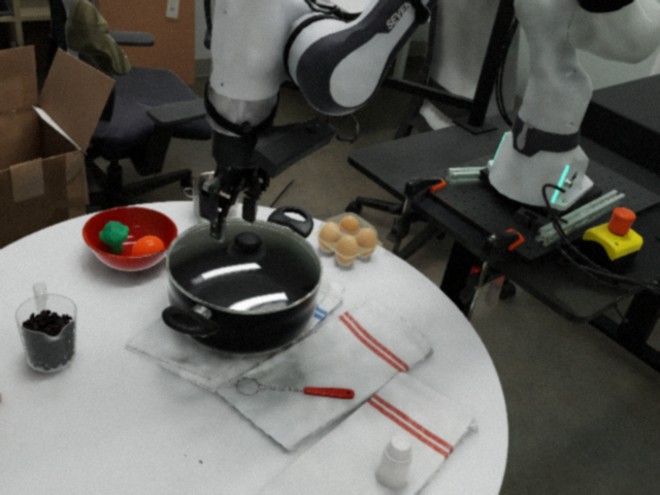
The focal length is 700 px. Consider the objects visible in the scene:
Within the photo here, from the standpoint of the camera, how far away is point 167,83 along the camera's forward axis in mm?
2414

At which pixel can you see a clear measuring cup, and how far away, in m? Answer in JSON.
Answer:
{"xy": [50, 353], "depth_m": 0.978}

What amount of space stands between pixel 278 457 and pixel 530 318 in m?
1.653

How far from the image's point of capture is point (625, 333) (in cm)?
222.8

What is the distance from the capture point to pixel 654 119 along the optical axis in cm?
161.5

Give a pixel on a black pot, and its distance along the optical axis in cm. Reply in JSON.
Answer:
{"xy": [216, 337], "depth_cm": 103.9}

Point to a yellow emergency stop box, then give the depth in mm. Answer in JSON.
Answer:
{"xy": [607, 243], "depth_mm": 1208}

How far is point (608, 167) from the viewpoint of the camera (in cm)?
158.3

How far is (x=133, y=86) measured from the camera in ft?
7.731

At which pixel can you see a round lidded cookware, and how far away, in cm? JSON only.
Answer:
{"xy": [265, 261], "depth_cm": 107.8}

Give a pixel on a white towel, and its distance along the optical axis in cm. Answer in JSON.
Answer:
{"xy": [359, 332], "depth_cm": 116.1}

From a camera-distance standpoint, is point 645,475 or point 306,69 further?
point 645,475

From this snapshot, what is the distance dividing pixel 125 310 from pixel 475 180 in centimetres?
71.4

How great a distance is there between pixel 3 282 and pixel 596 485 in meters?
1.550

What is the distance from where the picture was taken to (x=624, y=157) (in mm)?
1640

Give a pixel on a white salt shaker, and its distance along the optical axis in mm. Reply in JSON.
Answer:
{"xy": [388, 474], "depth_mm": 910}

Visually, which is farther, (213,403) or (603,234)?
(603,234)

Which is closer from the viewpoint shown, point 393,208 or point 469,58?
point 393,208

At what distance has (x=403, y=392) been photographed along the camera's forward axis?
1.062 meters

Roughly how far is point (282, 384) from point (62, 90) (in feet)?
2.891

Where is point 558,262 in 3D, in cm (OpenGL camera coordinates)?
(39.9, -2.6, -122.5)

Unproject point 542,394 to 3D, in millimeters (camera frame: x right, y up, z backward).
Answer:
(643, -444, -2119)

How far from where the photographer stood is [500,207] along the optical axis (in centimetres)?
133.8
